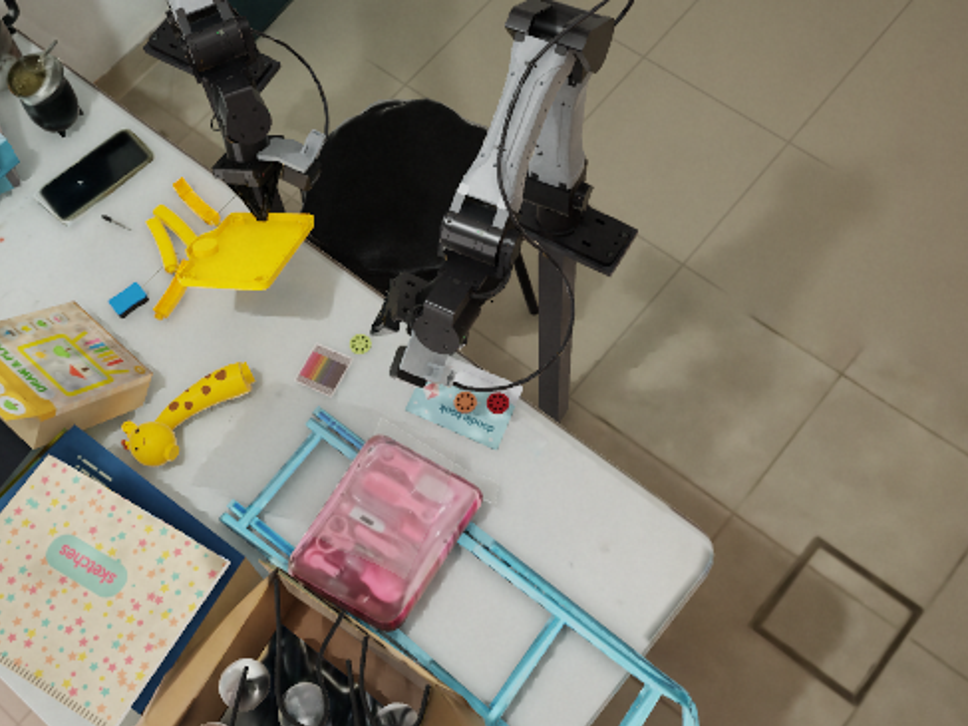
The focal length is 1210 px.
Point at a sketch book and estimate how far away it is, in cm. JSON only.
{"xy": [110, 603], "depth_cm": 141.9}
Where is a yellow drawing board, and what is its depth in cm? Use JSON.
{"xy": [221, 263], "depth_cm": 156.9}
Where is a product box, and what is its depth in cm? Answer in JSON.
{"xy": [54, 359], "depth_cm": 156.5}
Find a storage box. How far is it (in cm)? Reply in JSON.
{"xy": [241, 583], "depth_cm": 146.6}
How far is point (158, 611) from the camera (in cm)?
141.0
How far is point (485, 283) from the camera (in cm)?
136.6
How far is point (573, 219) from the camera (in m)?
1.660
